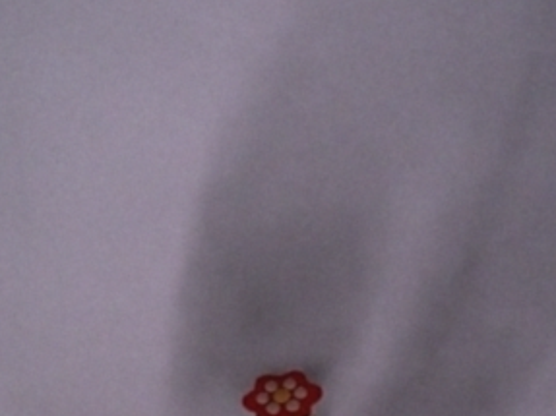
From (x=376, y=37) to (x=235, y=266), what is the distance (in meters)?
0.07

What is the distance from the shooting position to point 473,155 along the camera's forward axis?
12.2 cm

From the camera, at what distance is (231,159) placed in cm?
11.8

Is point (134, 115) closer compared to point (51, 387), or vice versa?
point (134, 115)

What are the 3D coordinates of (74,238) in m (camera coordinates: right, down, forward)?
(-0.058, 0.009, 0.121)

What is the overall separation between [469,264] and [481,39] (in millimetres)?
66

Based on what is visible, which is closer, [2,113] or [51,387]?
[2,113]

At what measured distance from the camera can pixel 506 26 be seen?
11.2cm

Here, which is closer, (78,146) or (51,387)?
(78,146)

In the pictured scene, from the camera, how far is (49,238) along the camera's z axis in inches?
4.74

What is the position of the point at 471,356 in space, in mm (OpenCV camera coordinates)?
(67, 51, 142)

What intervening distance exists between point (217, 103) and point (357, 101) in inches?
1.42

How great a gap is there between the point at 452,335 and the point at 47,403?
142 millimetres

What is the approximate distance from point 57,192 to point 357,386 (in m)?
0.11

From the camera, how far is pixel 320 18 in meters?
0.11

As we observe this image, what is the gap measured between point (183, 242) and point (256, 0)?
67mm

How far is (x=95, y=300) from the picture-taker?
127 mm

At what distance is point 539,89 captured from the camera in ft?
0.39

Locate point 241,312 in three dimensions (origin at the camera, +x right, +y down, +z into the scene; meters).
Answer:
(-0.011, 0.031, 0.131)

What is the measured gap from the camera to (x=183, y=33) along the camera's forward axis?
0.11 meters

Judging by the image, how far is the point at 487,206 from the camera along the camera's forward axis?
0.415 ft
